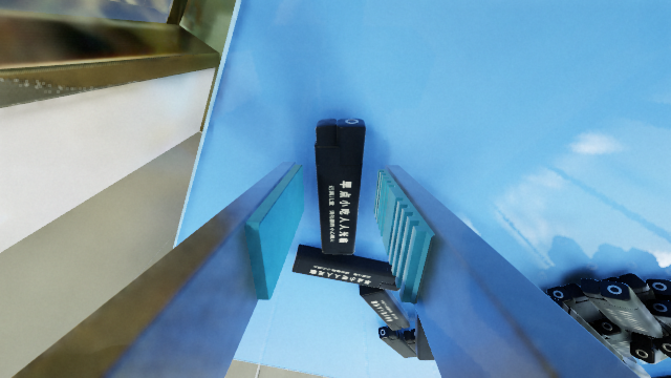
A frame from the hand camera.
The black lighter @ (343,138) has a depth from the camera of 7.3 cm.
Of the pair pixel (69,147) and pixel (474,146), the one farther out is pixel (69,147).
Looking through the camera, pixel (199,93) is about 84.6 cm away.
